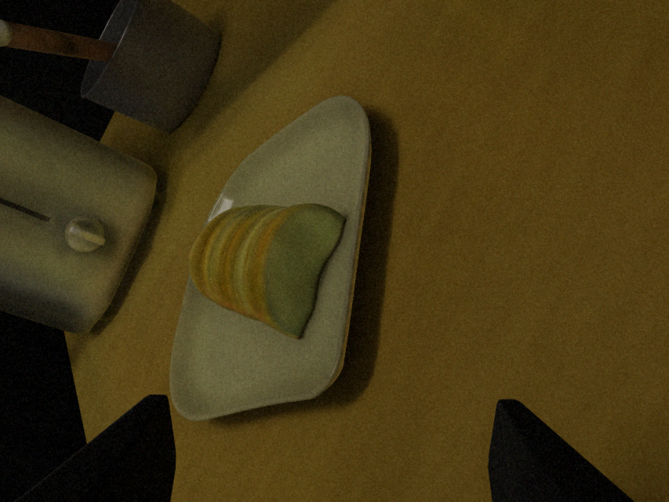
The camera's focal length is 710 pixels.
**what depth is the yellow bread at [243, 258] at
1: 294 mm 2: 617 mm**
1: 294 mm

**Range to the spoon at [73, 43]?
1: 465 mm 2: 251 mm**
1: 465 mm

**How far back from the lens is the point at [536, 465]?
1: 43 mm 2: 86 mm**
2: 86 mm

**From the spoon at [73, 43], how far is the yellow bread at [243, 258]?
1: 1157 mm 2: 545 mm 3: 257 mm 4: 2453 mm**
3: 257 mm

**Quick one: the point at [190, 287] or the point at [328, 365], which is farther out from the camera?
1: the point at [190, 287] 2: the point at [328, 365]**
1: the point at [190, 287]

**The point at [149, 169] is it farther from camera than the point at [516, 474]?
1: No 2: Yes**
2: Yes

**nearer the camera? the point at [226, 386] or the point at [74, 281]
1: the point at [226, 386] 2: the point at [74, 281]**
1: the point at [226, 386]

